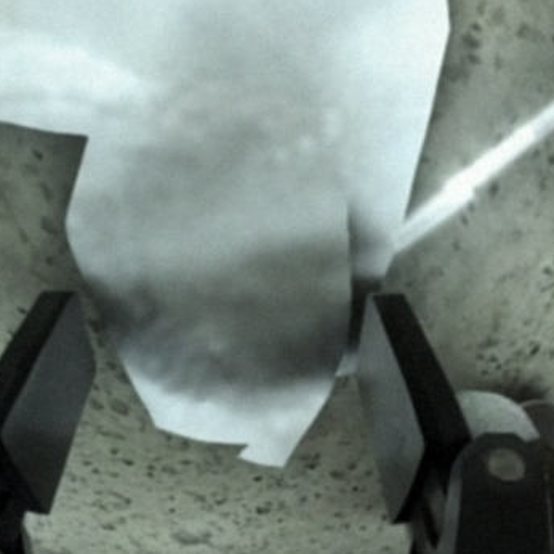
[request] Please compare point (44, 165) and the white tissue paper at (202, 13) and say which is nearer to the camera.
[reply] the white tissue paper at (202, 13)
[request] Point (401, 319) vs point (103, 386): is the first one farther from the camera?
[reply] no
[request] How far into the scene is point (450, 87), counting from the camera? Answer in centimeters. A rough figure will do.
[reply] 8 cm
